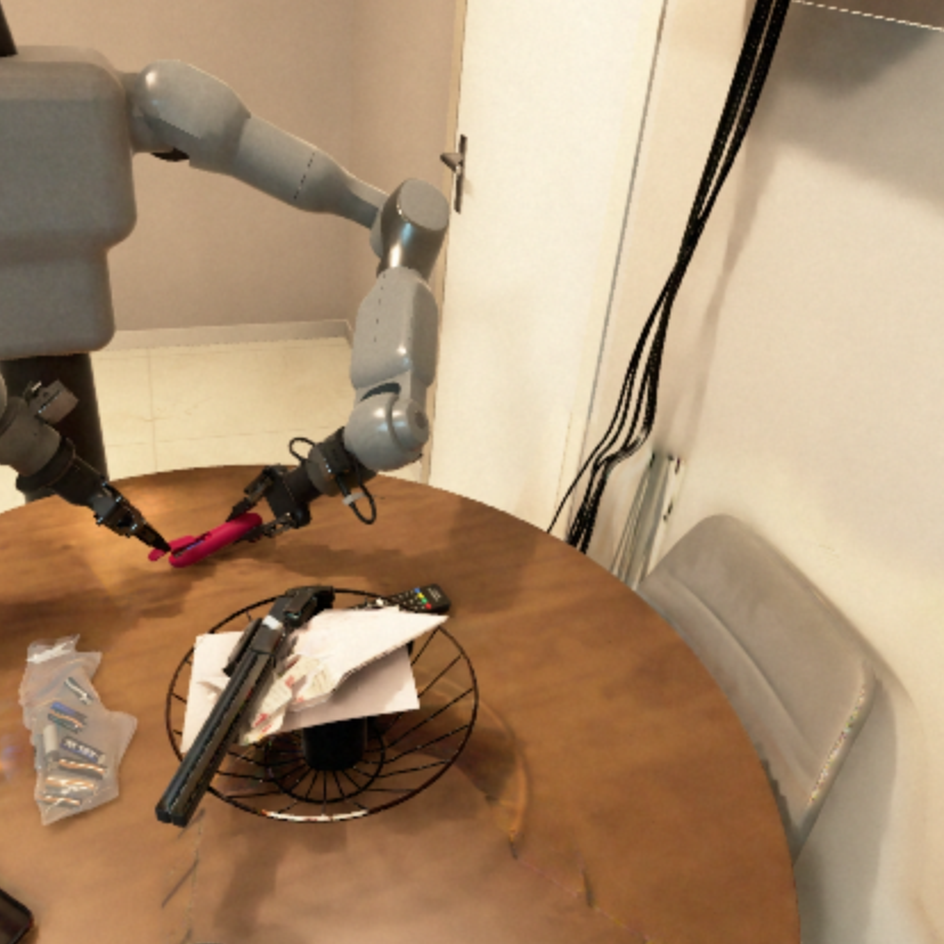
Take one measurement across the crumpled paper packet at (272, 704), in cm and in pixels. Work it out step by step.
Actual span ≈ 10.7 cm
Opposite edges: (249, 743), (304, 654)
Span in pixels = √((304 - 249)² + (743 - 654)²) = 105 px
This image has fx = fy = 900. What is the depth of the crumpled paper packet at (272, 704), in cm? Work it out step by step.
Depth = focal length × actual span / span in pixels = 900 × 10.7 / 105 = 91.7 cm
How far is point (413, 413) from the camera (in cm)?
106.4
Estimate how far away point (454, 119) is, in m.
2.150
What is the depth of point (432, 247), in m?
1.223
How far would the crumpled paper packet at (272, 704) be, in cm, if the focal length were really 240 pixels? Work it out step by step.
Depth = focal length × actual span / span in pixels = 240 × 10.7 / 105 = 24.5 cm
